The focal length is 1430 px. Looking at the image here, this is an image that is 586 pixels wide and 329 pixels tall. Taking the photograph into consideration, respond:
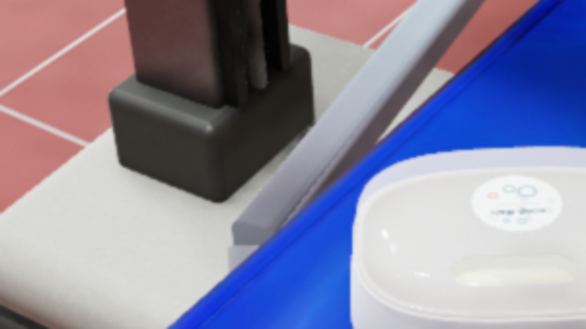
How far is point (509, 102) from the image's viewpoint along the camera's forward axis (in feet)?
2.407

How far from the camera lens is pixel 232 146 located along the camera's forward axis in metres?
1.275

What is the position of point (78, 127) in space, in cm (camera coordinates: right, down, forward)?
(-26.6, -4.6, 176.5)

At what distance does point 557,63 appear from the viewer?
0.759 m

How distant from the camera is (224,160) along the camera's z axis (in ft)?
4.171

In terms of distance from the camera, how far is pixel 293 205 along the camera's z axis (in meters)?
0.940

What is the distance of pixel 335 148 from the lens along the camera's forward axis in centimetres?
98.7

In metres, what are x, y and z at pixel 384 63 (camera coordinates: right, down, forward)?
(0.068, -0.075, 1.067)

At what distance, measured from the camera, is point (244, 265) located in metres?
0.646

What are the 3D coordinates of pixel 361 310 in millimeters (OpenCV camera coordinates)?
(28, 60, 589)

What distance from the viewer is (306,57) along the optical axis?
4.389 ft

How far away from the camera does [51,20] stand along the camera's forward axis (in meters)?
1.980

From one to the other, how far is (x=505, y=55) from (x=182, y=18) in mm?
509
